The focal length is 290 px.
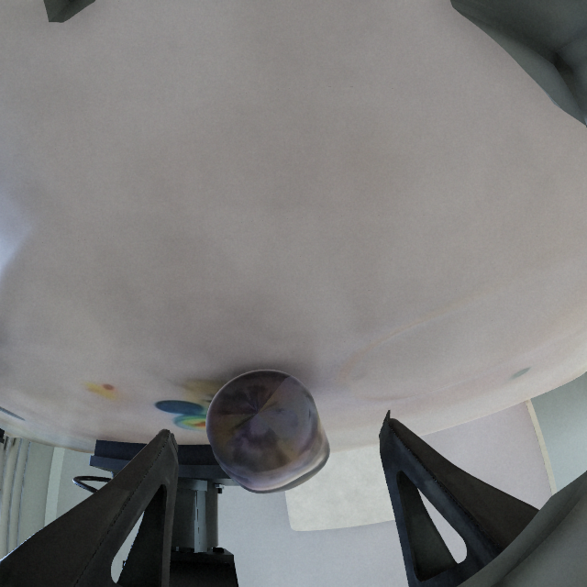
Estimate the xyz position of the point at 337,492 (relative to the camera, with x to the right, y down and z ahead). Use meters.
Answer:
(0.133, 0.596, 0.728)

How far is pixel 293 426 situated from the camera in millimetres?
81

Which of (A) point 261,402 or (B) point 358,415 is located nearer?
(A) point 261,402

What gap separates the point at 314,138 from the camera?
42 mm

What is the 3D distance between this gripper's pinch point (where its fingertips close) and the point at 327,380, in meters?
0.030

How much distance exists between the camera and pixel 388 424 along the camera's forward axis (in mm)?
92

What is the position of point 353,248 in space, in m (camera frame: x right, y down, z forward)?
(0.013, -0.010, 0.061)

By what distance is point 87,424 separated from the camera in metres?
0.172

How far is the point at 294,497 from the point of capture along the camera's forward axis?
2.440 feet

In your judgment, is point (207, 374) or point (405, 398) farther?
point (405, 398)

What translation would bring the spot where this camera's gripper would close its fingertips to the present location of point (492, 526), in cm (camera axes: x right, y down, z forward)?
(4.7, -0.2, -5.7)

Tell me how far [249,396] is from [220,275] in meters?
0.045

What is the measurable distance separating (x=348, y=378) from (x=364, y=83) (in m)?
0.100

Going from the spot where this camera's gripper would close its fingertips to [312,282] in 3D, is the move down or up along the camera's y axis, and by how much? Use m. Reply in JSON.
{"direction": "up", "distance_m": 0.055}

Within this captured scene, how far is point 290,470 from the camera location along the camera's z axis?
0.260 feet

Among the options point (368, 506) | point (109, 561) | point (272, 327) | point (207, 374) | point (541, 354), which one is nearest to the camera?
point (109, 561)

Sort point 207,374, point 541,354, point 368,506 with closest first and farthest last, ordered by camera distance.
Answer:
point 207,374
point 541,354
point 368,506

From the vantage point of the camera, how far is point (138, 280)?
6.4cm

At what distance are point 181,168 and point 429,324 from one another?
8.1cm

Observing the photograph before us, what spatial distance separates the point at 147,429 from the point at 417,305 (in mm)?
185

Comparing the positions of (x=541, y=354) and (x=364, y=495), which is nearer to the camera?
(x=541, y=354)

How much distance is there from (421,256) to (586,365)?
28.9cm

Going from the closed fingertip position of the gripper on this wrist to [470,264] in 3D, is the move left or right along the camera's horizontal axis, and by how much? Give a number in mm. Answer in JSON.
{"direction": "right", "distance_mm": 51}

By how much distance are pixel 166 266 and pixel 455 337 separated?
9.6cm

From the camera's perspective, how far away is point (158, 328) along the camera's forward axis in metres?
0.079

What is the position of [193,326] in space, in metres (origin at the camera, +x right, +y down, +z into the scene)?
(-0.028, 0.009, 0.079)

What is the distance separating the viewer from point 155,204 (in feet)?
0.161
